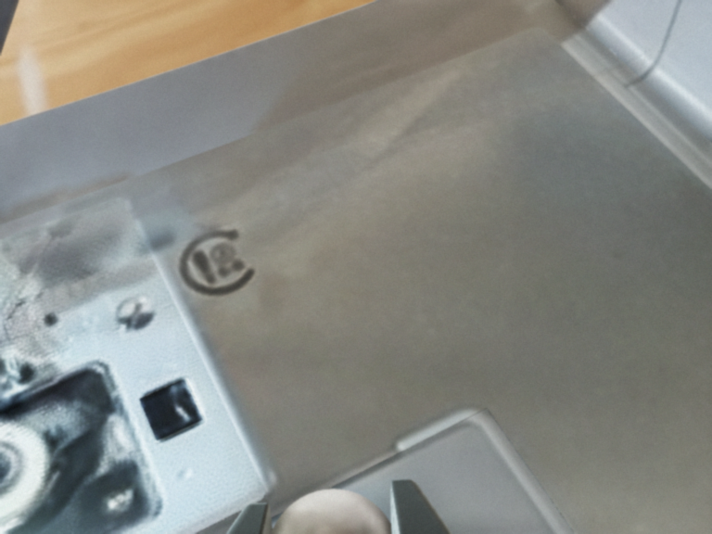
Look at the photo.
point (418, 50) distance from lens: 201 millimeters.
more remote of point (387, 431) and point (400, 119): Point (400, 119).
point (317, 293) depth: 159 millimeters.
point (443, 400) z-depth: 145 millimeters.
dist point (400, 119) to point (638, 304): 68 millimeters.
